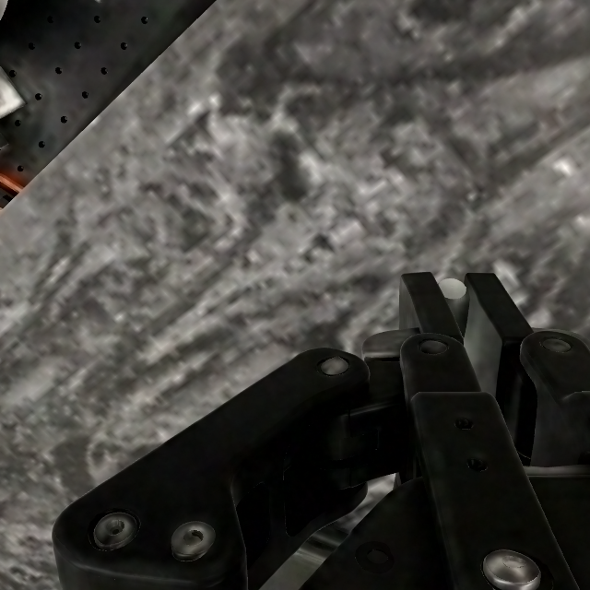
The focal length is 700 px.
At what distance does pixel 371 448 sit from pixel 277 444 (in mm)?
26

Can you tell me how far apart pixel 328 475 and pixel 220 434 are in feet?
0.094

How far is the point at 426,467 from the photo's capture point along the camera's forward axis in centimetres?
8.7

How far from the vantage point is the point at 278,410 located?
4.10 inches

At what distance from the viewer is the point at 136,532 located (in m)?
0.082

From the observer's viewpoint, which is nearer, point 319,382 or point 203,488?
point 203,488

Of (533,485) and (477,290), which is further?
(477,290)

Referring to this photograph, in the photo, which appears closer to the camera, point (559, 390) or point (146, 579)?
point (146, 579)

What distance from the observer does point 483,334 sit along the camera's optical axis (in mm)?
144

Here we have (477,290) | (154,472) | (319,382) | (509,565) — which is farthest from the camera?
(477,290)

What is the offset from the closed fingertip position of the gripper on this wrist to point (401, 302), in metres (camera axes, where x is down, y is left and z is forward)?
(-0.001, 0.011, -0.004)

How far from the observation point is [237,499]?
0.310ft

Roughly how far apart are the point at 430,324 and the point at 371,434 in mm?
29

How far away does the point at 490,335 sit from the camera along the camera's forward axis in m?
0.139

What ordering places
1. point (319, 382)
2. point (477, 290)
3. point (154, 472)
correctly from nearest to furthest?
point (154, 472) → point (319, 382) → point (477, 290)

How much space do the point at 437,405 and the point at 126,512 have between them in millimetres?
43

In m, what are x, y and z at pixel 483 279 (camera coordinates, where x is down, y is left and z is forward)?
(-0.003, -0.043, 0.159)

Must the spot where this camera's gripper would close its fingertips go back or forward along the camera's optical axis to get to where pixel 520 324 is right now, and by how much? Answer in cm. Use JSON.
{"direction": "back", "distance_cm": 3.1}

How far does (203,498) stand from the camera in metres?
0.086

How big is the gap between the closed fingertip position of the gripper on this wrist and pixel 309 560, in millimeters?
230

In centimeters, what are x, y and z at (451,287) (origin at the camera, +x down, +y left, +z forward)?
(-0.2, -3.5, 15.7)

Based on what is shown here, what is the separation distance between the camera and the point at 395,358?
0.132m

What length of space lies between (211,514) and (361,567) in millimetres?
19

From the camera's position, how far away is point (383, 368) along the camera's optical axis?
12.8cm

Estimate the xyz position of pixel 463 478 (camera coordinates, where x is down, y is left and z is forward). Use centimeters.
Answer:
(2.2, -2.0, 8.2)
